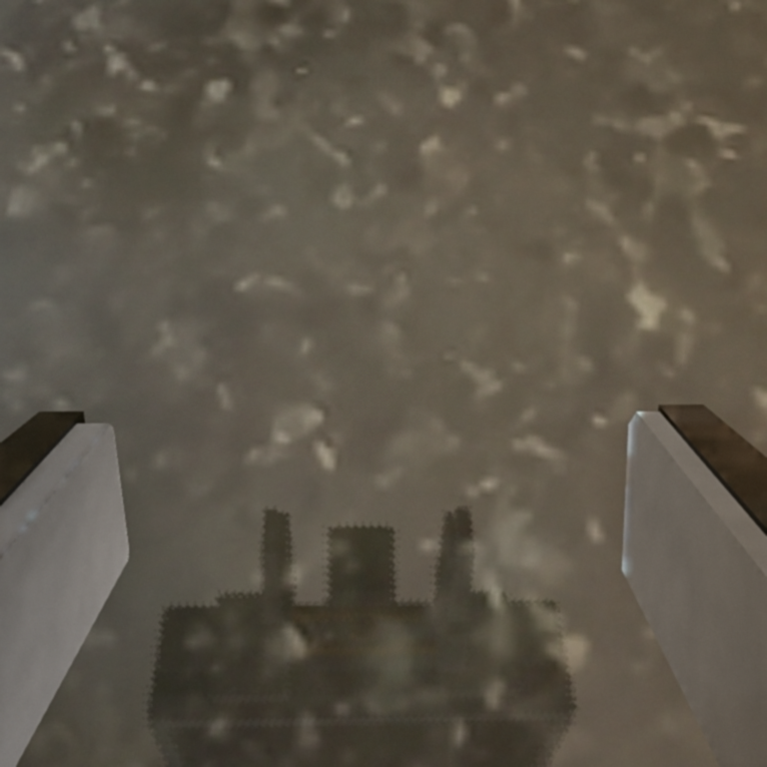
Operator: teleop check: sideways distance from claw to the spot at pixel [215, 547]?
A. right 0.03 metres
B. left 0.03 metres
Robot: B
Operator: Would the gripper still be short of the spot at pixel [215, 547] after advancing 0.11 metres in the direction it points?
A. Yes
B. No
Robot: B
Operator: What do the fingertips have to move, sideways, up/down and forward/back, to reach the spot at pixel [138, 21]?
A. right 0.05 metres; up 0.05 metres; forward 0.13 metres
B. right 0.05 metres; down 0.05 metres; forward 0.13 metres
C. left 0.05 metres; down 0.05 metres; forward 0.13 metres
D. left 0.05 metres; up 0.05 metres; forward 0.13 metres
Robot: D
Operator: In the wrist image, what vertical offset does the spot at pixel [215, 547] have from the end effector's pointing axis?
A. up 0.05 metres
B. down 0.05 metres
Robot: B
Operator: How much approach distance remains between the fingertips and the spot at pixel [359, 344]?
A. 0.09 metres
B. 0.05 metres
Robot: A
Operator: does the gripper's pointing line pass within 0.03 metres of the spot at pixel [359, 344]
A. No
B. Yes
Robot: B
